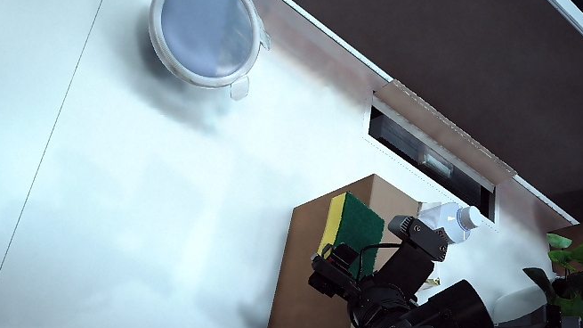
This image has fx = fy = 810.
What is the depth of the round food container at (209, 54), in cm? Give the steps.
True size ≈ 16.4 cm
Edge pixels: (151, 1), (258, 54)
Apparent size = √((258 - 151)² + (54 - 1)²) = 119 px
Distance = focal length × true size / apparent size = 810 × 16.4 / 119 = 111.6 cm
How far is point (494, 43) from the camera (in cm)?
133.8
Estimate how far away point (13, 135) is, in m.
0.93
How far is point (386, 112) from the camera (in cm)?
145.5
